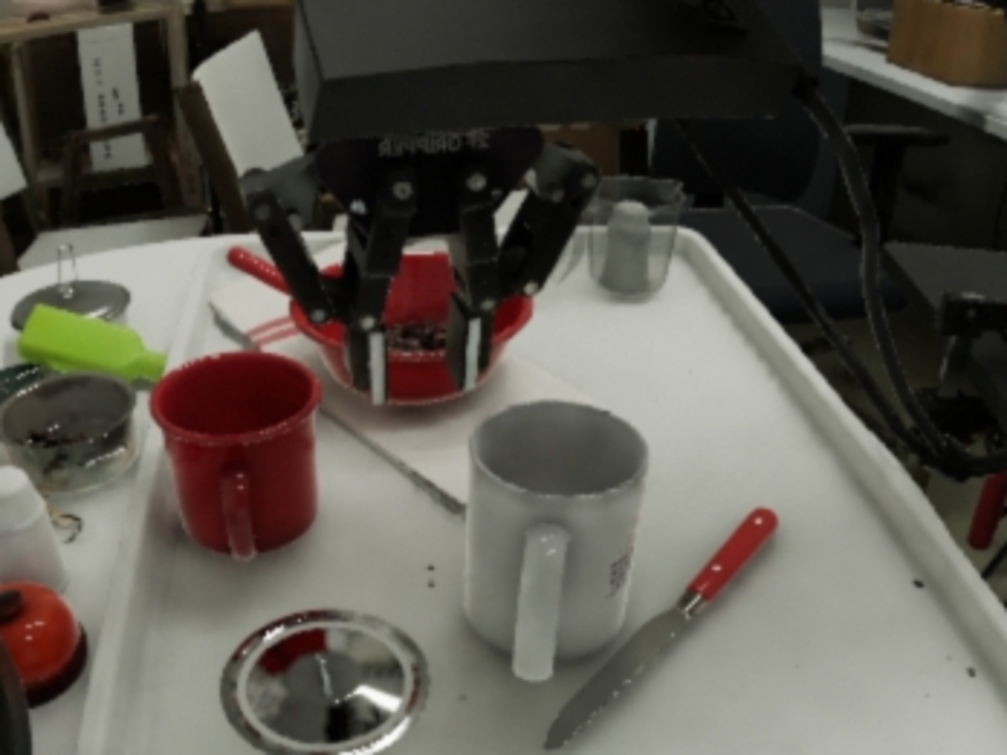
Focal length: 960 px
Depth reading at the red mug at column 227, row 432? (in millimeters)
554 millimetres
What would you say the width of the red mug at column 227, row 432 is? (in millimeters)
80 millimetres
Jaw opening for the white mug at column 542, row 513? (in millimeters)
77 millimetres
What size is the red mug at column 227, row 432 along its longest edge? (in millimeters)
116 millimetres
